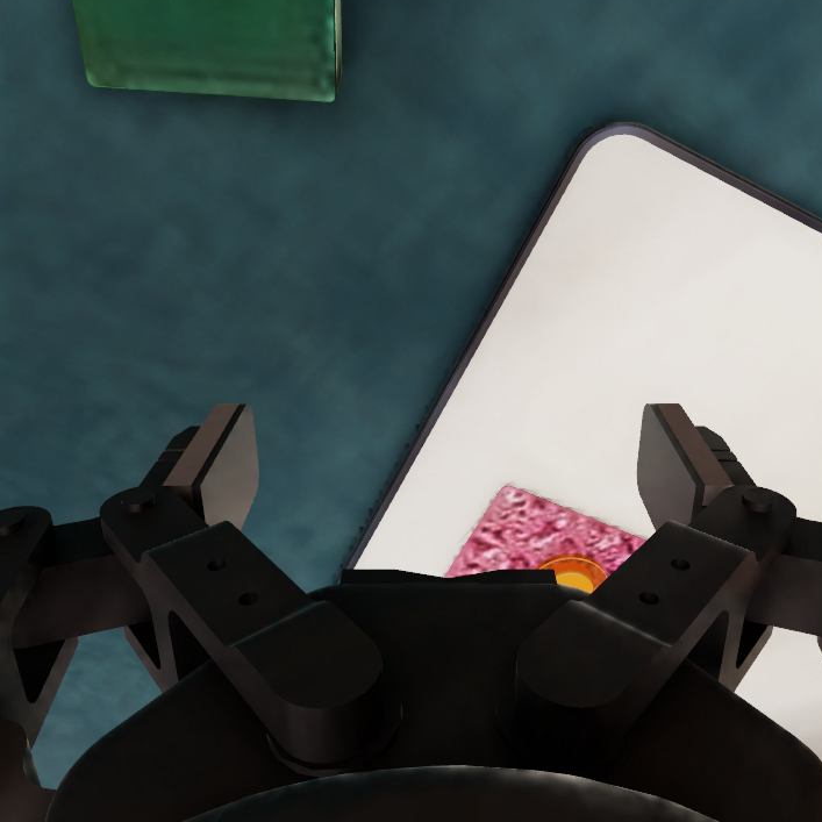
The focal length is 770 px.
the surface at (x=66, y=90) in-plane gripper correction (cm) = left 10.8, up 7.0
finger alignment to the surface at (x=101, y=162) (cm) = left 10.2, up 5.0
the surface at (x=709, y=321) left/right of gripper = right
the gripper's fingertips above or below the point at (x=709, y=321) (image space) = below
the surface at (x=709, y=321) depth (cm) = 24.4
